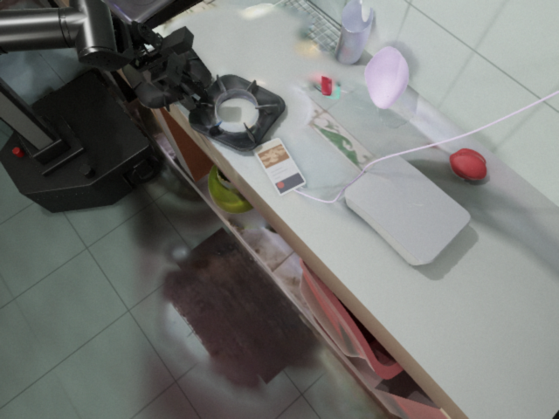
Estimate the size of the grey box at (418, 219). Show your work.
Real size ≈ 25.8 cm
Endpoints: (367, 171), (447, 246)
Size in the image = sqrt((447 - 367)^2 + (246 - 171)^2) = 110 px
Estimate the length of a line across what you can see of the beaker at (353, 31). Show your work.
Real size ≈ 8.2 cm
Endpoints: (340, 29), (368, 35)
Size in the image = sqrt((368 - 340)^2 + (35 - 29)^2) = 29 px
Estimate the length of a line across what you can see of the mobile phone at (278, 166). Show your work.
Real size ≈ 8.6 cm
Endpoints: (266, 174), (292, 158)
Size in the image = sqrt((292 - 266)^2 + (174 - 158)^2) = 31 px
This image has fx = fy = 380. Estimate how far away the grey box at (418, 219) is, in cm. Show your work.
Distance = focal length * real size / size in the image = 380 * 25.8 / 110 = 89.1 cm
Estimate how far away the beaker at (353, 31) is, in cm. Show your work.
Distance = focal length * real size / size in the image = 380 * 8.2 / 29 = 107.4 cm
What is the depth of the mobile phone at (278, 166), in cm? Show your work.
Distance = focal length * real size / size in the image = 380 * 8.6 / 31 = 105.4 cm
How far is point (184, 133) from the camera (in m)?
1.554
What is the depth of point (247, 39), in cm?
122.8
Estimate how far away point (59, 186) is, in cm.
174.0
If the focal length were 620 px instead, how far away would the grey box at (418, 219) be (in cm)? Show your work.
Distance = focal length * real size / size in the image = 620 * 25.8 / 110 = 145.4 cm
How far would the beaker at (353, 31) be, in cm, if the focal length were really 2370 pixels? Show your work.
Distance = focal length * real size / size in the image = 2370 * 8.2 / 29 = 670.1 cm
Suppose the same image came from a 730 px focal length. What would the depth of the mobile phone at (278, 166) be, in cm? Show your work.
Distance = focal length * real size / size in the image = 730 * 8.6 / 31 = 202.5 cm
